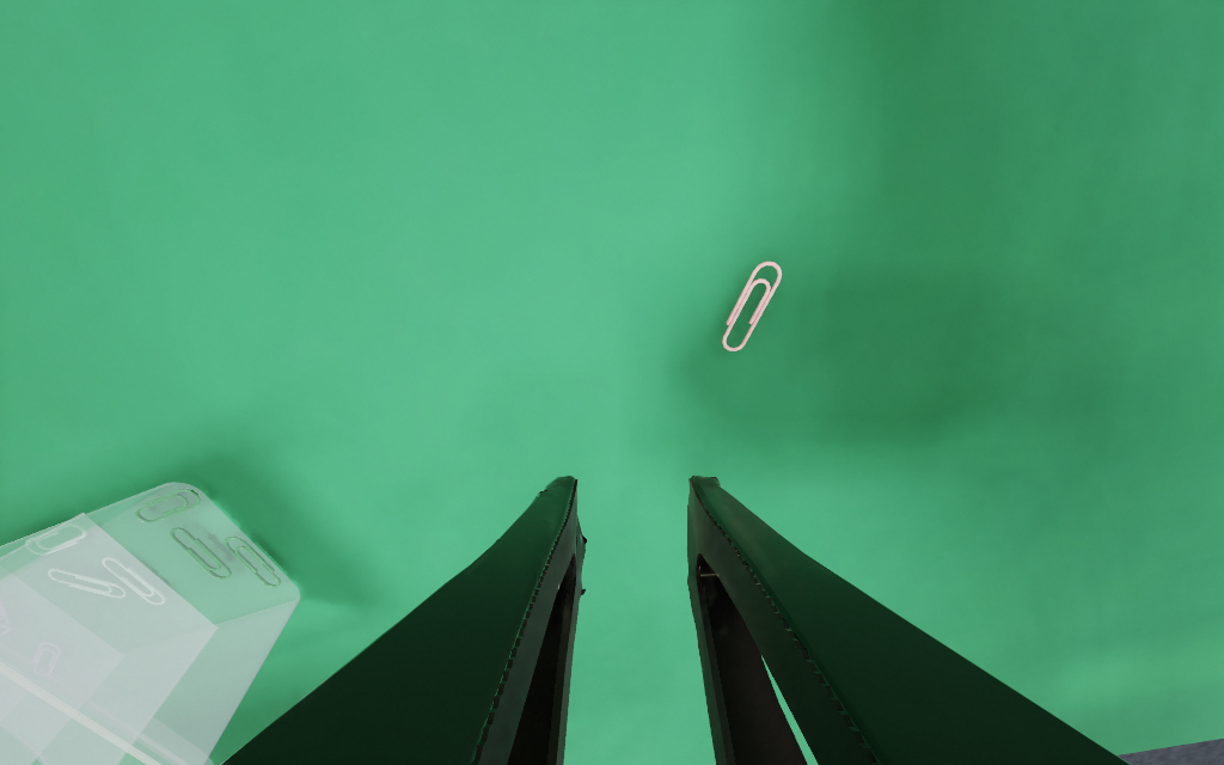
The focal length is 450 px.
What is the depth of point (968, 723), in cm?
3.0
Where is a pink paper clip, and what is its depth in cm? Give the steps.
Position in the image: (732, 319)
Edges: (727, 350), (774, 261)
Size in the image = √((774 − 727)² + (350 − 261)²) = 101 px
Actual size ≈ 2.8 cm
Depth = focal length × actual size / size in the image = 450 × 2.8 / 101 = 12.5 cm
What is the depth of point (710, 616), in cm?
7.1
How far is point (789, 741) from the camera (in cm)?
6.1
